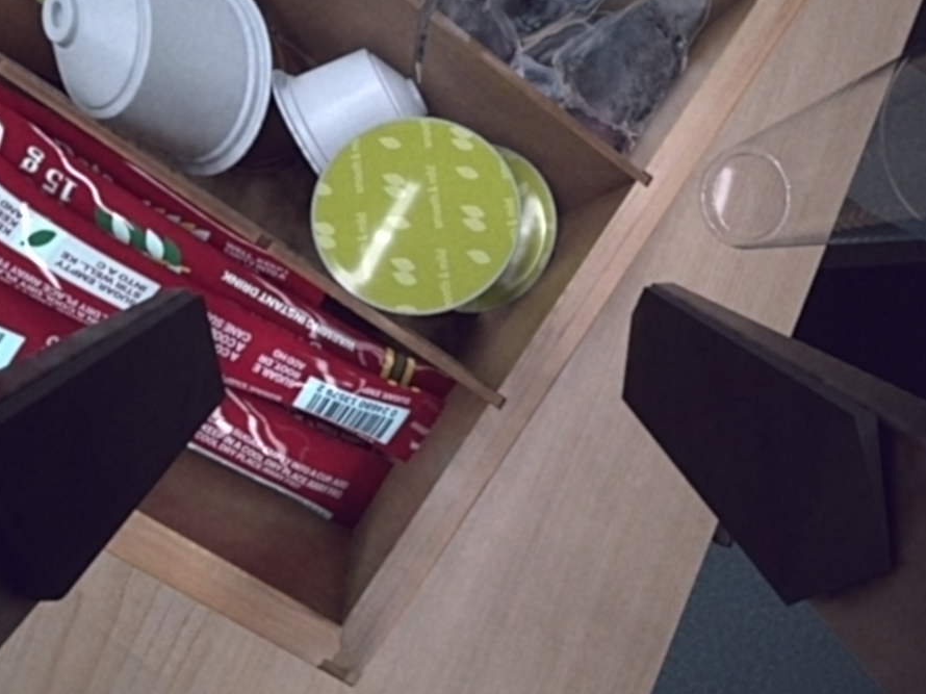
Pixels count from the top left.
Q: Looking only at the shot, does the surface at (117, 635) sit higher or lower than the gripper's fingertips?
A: lower
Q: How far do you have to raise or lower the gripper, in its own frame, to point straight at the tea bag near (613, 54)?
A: up by 6.1 cm
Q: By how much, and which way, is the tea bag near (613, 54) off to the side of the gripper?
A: right by 5.5 cm
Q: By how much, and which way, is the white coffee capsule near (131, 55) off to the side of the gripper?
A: left by 6.4 cm
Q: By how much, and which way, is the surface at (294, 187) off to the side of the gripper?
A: left by 5.1 cm
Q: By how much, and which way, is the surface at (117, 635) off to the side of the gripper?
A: left by 12.6 cm
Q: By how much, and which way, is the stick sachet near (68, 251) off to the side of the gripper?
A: left by 8.6 cm
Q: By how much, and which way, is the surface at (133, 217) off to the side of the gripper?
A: left by 7.6 cm
